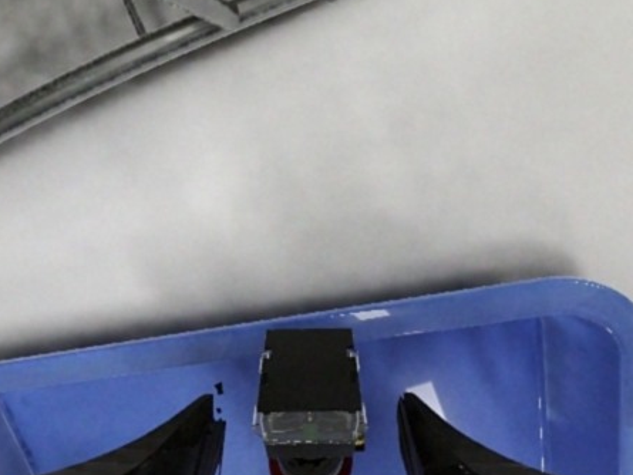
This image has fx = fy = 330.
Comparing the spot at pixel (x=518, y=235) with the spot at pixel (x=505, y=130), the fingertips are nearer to the spot at pixel (x=518, y=235).
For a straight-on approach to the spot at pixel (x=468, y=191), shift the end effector 2.6 inches right and 3.4 inches up.
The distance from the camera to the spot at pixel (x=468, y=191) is 5.4 inches.
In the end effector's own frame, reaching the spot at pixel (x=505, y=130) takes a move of 3.0 inches right, 4.3 inches up and 0.6 inches forward.
